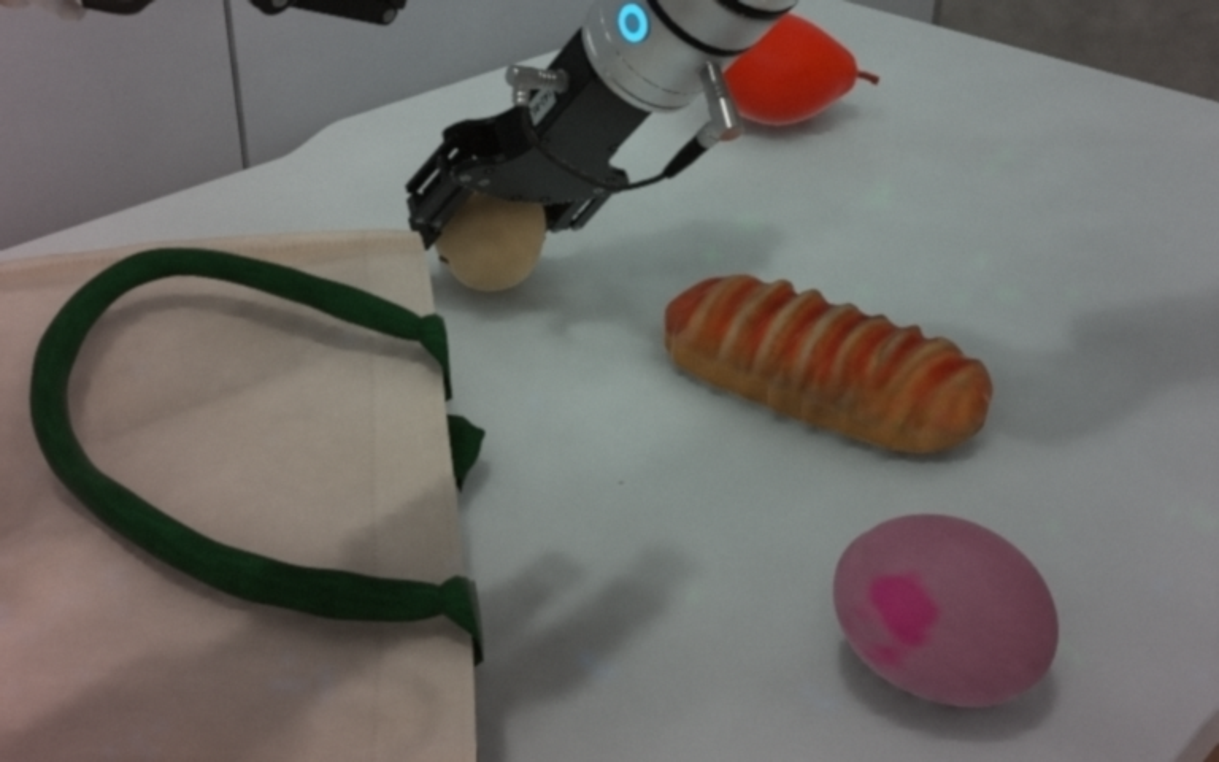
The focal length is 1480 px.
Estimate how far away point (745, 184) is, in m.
0.819
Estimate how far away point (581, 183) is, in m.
0.664
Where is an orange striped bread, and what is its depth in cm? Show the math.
Location: (926, 386)
Edges: (666, 305), (986, 417)
Size in pixels = sqrt((986 - 666)^2 + (417 - 305)^2) = 339 px
Physical size ≈ 14.4 cm
Distance from the camera = focal length * physical size / size in pixels = 1480 * 14.4 / 339 = 62.9 cm
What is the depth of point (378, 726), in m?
0.380
